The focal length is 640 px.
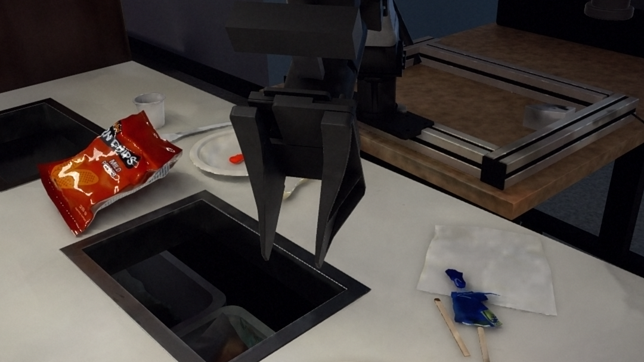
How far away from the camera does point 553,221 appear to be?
84.06 inches

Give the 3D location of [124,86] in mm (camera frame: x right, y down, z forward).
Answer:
(-354, -170, 1166)

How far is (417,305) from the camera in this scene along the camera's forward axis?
600 mm

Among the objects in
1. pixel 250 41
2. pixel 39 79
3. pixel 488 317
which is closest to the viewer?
pixel 250 41

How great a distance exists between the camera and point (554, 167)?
0.939 m

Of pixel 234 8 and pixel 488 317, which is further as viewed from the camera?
pixel 488 317

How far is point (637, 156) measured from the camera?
1.791 metres

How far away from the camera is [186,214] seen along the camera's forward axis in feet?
2.569

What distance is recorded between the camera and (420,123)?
988mm

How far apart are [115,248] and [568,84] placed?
0.827 m

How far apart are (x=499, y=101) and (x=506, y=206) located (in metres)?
0.372

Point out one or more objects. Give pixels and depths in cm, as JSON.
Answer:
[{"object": "small blue wrapper", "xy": [471, 300], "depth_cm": 58.8}, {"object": "plastic spoon", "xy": [180, 134], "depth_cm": 95.6}, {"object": "orange packet", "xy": [142, 162], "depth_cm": 75.9}]

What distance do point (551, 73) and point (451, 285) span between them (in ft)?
2.742

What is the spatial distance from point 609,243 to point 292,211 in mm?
1516

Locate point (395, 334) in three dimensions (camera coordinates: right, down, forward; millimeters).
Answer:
(66, 137, 567)

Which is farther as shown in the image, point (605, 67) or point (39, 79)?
point (605, 67)

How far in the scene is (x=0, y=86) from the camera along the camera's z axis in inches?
45.13

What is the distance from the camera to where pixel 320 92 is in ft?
1.521
